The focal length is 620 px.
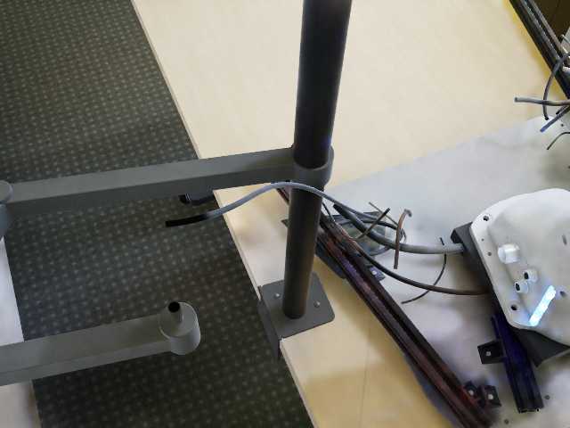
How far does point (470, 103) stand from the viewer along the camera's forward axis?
3.423 feet

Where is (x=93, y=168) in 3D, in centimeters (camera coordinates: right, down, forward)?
(-57.8, -13.5, 187.2)

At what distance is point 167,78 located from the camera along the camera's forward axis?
1.052 meters

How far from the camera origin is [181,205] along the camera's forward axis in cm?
180.6

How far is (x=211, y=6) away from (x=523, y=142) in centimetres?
60.6

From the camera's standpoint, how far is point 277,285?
33.11 inches

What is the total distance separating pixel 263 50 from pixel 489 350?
2.067 feet

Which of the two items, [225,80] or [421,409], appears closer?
[421,409]

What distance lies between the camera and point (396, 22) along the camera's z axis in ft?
3.769

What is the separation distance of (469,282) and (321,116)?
458 mm

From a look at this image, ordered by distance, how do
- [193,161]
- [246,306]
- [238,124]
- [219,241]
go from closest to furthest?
[193,161]
[238,124]
[246,306]
[219,241]

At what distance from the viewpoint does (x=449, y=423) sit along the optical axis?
2.472 ft

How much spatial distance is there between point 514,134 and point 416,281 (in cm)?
32.4

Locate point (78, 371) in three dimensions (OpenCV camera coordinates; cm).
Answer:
(-50.7, 38.7, 152.9)

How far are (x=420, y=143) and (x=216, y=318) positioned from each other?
829 mm

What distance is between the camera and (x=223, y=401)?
1495 mm

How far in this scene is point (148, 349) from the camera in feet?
1.412

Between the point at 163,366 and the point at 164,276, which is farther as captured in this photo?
the point at 164,276

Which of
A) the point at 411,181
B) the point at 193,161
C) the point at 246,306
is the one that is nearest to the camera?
the point at 193,161

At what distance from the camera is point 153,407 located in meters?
1.484

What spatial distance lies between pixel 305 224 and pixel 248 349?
101.6cm

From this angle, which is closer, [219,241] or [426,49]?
[426,49]

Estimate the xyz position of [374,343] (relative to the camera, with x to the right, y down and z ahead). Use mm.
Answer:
(116, 168, 806)
